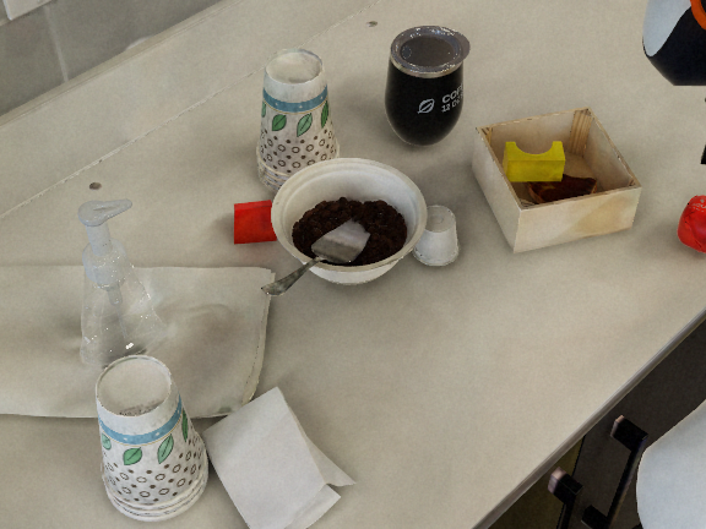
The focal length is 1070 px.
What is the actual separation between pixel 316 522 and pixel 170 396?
177 mm

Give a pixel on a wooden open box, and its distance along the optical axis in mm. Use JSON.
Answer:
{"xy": [522, 228], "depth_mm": 1080}

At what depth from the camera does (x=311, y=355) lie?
102.1 cm

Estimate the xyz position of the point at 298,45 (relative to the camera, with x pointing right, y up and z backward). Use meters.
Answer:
(-0.068, 0.274, -1.339)

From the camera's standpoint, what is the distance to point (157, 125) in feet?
4.066

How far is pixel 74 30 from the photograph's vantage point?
3.593 feet

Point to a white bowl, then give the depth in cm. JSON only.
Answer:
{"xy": [402, 191], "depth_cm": 109.7}

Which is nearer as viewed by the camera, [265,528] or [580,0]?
[265,528]

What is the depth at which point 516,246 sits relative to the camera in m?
1.100

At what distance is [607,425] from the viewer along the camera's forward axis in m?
1.100

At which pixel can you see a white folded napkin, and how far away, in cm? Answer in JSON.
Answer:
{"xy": [255, 478], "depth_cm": 89.7}

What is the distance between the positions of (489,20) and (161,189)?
0.496 metres

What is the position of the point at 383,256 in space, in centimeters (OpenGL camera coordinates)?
(3.0, 0.8, -105.6)

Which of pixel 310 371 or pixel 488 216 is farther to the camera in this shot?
pixel 488 216

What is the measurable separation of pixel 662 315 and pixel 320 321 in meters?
0.337

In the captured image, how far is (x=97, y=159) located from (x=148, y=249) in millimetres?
154

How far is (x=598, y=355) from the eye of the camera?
3.348 feet

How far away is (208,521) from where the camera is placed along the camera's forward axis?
0.905m

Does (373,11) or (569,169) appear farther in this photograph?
(373,11)

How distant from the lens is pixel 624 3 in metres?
1.402
